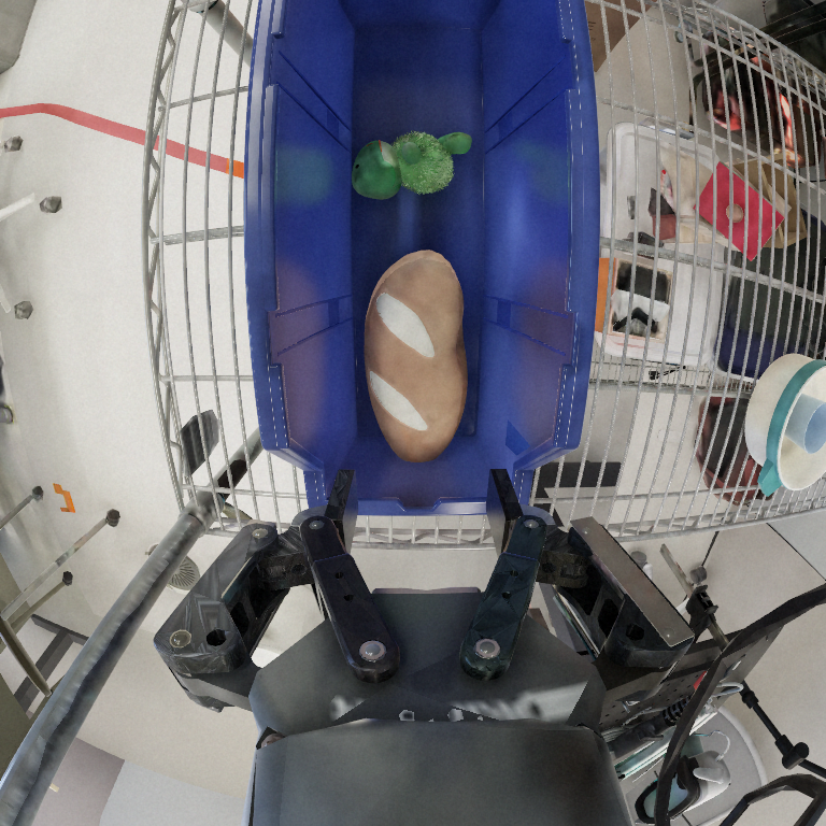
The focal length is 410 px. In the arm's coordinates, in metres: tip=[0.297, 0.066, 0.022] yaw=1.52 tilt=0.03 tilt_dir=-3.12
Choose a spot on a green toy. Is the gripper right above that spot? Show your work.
Green toy: at (394, 164)
Where the gripper would land: (419, 421)
Gap right in the picture ≈ -0.016 m
Gap up in the picture ≈ 0.157 m
Picture right, in the arm's axes = (cos(yaw), sin(yaw)) = (cos(1.52), sin(1.52)) = (0.051, 0.999)
Picture up, in the arm's axes = (-sin(yaw), cos(yaw)) = (-0.999, 0.051)
Move = gap right × picture right + gap up × picture up = -0.016 × (0.051, 0.999) + 0.157 × (-0.999, 0.051) = (-0.158, -0.008) m
Target = tip + move = (0.297, 0.066) + (-0.158, -0.008) = (0.139, 0.058) m
Length of the move = √((-0.158)² + (-0.008)²) = 0.158 m
Lined up (within 0.02 m)? 0.158 ≥ 0.02, so no
